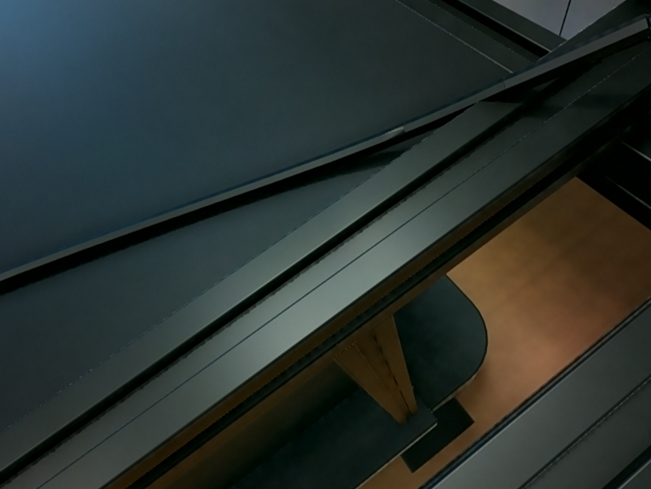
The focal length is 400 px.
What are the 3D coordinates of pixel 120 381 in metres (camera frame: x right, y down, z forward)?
(-0.054, 0.036, 0.110)

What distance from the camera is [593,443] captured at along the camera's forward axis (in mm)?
84

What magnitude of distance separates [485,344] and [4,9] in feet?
2.22

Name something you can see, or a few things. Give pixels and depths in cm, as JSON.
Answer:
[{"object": "black cable", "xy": [94, 243], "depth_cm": 15.8}]

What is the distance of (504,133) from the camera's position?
0.12 m

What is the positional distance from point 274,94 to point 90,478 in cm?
15.4

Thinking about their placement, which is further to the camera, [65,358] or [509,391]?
[509,391]

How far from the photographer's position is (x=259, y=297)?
116 millimetres

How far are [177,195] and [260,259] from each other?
7.1 centimetres

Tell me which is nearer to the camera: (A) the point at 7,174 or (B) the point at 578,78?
(B) the point at 578,78

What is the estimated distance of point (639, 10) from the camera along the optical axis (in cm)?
12.8

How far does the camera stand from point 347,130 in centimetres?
16.4

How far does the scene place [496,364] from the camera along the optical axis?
2.626 feet

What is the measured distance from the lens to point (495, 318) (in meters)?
0.84

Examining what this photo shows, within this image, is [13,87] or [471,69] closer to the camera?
[471,69]

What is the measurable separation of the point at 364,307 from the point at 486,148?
62 mm

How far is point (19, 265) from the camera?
16.0cm

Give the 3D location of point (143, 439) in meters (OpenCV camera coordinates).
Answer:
(-0.045, 0.048, 0.102)
